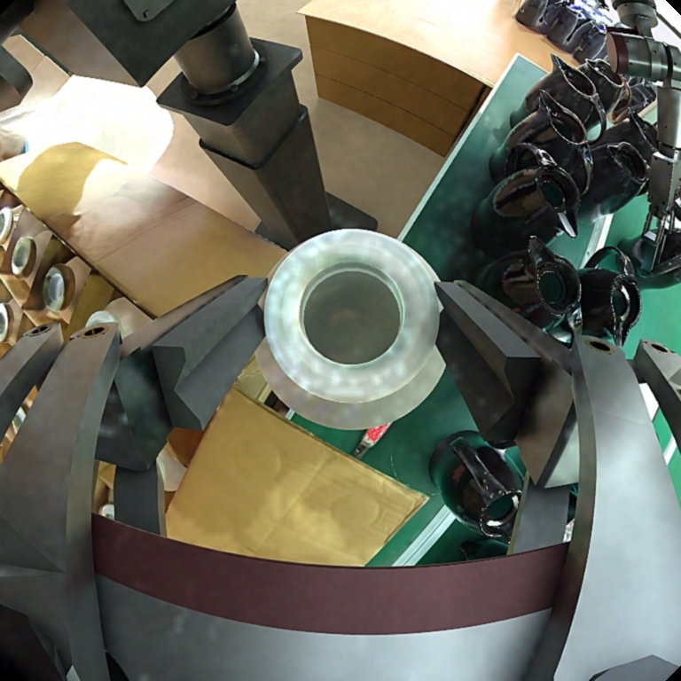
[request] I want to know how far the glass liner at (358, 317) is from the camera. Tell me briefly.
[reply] 24.9 cm or so.
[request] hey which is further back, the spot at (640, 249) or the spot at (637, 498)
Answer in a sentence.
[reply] I'd go with the spot at (640, 249).
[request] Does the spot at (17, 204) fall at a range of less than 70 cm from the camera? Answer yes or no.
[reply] Yes.
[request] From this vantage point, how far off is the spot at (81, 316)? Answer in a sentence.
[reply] That's 29.7 cm.
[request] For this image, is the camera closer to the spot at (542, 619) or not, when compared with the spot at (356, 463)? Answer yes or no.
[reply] Yes.
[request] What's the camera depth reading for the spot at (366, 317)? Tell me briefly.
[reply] Roughly 24.8 cm from the viewpoint.
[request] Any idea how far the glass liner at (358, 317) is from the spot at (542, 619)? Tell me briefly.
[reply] approx 23.9 cm
